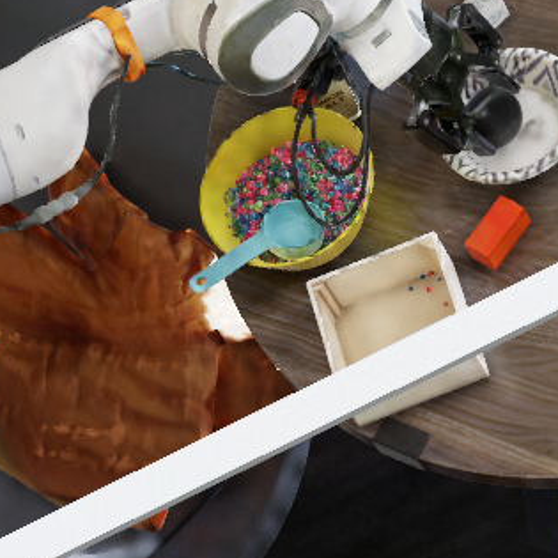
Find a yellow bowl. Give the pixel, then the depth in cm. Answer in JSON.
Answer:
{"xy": [284, 126], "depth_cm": 295.2}

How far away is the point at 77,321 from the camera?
3585 millimetres

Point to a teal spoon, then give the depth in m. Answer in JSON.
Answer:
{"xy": [294, 232], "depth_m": 2.914}

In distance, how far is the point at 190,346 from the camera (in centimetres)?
348.8

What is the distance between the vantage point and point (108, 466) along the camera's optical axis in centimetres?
357.8

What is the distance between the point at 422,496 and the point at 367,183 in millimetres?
1117

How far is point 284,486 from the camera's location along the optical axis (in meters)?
3.547

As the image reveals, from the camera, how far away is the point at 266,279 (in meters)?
2.937

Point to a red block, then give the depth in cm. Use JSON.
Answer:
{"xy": [488, 243], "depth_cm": 284.0}

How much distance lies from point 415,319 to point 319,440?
1.189 m

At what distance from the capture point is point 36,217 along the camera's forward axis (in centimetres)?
276.0

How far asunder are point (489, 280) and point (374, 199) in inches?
6.14

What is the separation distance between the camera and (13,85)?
8.757 feet

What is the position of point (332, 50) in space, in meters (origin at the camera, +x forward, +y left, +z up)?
(2.810, -0.049, 0.212)

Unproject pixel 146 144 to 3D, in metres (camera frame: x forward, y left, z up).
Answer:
(3.619, 0.158, 0.160)

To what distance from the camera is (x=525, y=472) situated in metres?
2.752
